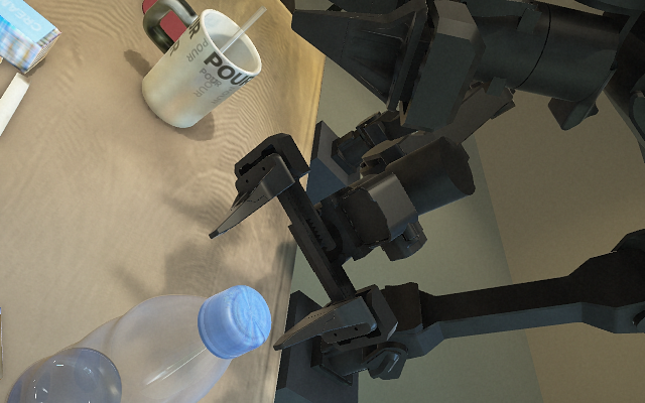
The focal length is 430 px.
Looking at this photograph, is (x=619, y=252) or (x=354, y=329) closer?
(x=354, y=329)

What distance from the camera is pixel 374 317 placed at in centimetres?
33.8

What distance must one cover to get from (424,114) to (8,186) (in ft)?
1.143

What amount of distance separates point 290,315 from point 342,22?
433 mm

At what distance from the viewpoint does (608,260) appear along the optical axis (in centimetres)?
45.8

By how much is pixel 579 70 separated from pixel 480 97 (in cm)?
25.2

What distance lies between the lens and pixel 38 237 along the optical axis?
0.364m

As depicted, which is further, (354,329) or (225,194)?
(225,194)

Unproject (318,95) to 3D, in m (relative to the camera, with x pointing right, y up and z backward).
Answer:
(-0.008, 0.247, -0.998)

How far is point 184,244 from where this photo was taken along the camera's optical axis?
48.5cm

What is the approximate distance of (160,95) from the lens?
52.3 centimetres

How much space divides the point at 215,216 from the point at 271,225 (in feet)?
0.344

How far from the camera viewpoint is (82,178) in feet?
1.383

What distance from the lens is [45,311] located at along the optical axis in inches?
13.48

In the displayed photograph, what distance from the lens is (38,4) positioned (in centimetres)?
47.9

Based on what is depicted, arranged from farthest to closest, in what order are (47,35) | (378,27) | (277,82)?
(277,82) → (47,35) → (378,27)

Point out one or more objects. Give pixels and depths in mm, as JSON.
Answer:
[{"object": "long white strip", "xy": [9, 107], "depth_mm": 389}, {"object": "white mug", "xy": [188, 73], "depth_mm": 498}]

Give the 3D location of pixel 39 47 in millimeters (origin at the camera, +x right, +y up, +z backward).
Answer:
(-265, 144, -404)
